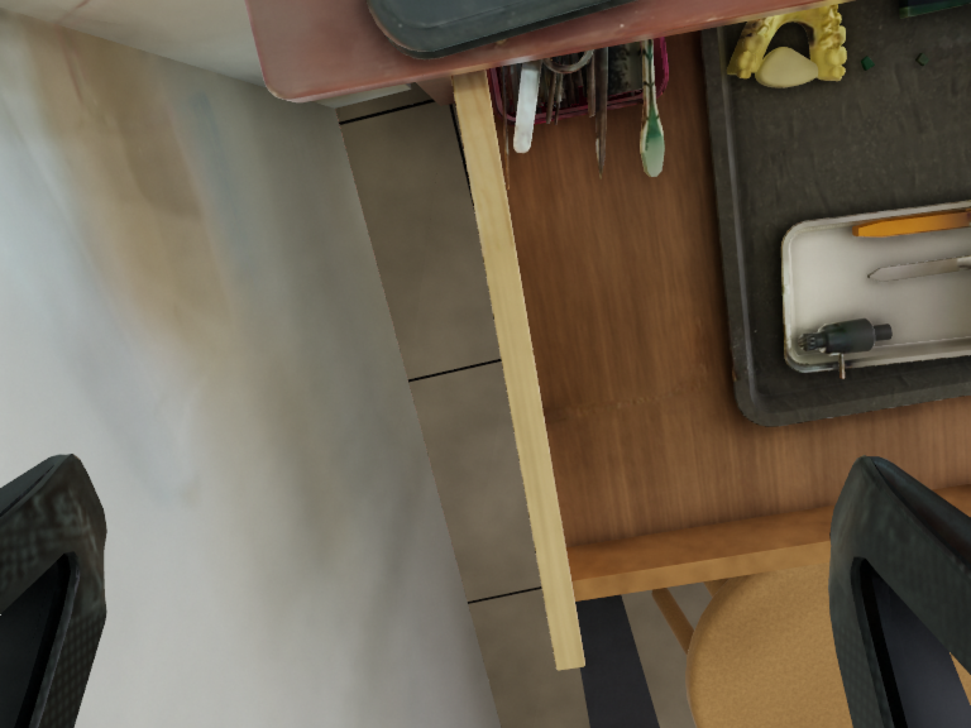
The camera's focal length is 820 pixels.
<question>Project the fingertip-to-yellow dental cast vector onto the approach axis: how long is it?
a: 60 centimetres b: 40 centimetres c: 27 centimetres</question>
<answer>b</answer>
<question>lateral offset of the yellow dental cast from the end effector's fingertips.
a: left: 17 centimetres b: right: 17 centimetres</question>
<answer>b</answer>
<question>What is the fingertip distance to the surface at (519, 291)?
a: 76 centimetres b: 28 centimetres c: 46 centimetres d: 17 centimetres</question>
<answer>b</answer>
<question>Horizontal alignment with the surface at (521, 6) requires moving which way, left or right?
a: right b: left</question>
<answer>a</answer>
<question>How far must the fingertips go to be at the surface at (460, 77)?
a: 29 centimetres b: 57 centimetres c: 115 centimetres d: 14 centimetres</question>
<answer>a</answer>
